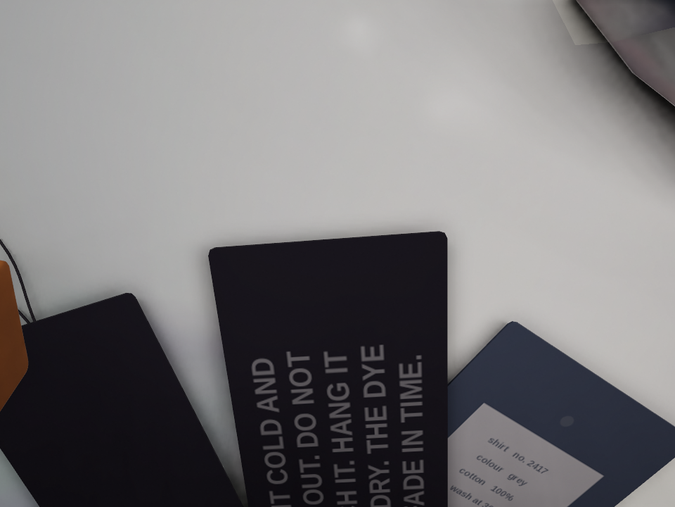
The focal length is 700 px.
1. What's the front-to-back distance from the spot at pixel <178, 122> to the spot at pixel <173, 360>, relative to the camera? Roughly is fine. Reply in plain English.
Around 1 inch, I think.
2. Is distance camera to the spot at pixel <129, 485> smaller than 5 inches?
no
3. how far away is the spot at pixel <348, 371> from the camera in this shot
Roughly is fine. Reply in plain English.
I'd estimate 6 inches.
